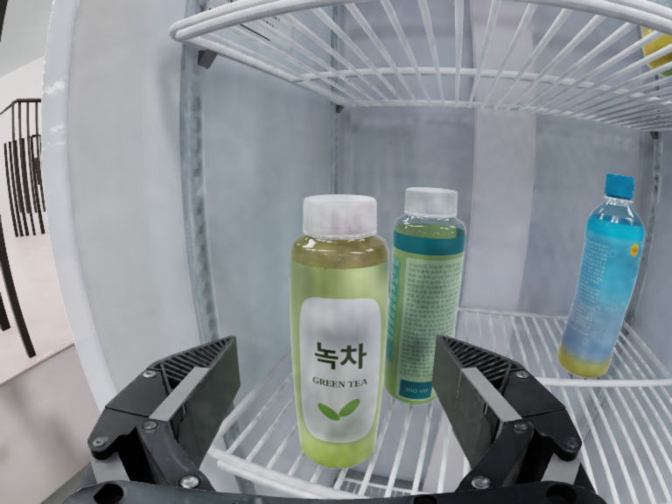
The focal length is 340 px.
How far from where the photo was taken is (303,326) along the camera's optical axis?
180 mm

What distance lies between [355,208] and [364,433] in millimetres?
140

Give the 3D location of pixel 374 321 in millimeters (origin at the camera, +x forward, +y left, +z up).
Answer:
(176, -20, -36)

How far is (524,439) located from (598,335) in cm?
28.4

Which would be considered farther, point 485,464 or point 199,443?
point 199,443

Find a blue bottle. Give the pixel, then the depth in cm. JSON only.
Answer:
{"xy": [612, 241], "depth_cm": 23.6}

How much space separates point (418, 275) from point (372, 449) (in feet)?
0.422

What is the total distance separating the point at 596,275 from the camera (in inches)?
9.95

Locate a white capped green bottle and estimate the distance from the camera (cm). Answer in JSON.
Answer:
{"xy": [336, 281], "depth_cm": 16.5}

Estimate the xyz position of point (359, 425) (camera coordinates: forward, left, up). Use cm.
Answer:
(19.1, -1.4, -10.7)

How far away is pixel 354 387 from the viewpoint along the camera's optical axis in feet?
0.595

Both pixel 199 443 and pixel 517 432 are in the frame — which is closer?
pixel 517 432

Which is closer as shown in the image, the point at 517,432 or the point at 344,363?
the point at 517,432

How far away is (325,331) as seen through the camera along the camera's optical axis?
174mm

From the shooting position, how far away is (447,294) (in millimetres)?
239

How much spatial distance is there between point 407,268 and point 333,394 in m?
0.104

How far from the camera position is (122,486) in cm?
3.7

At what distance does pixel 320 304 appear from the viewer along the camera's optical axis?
0.559 ft

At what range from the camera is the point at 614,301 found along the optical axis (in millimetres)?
243
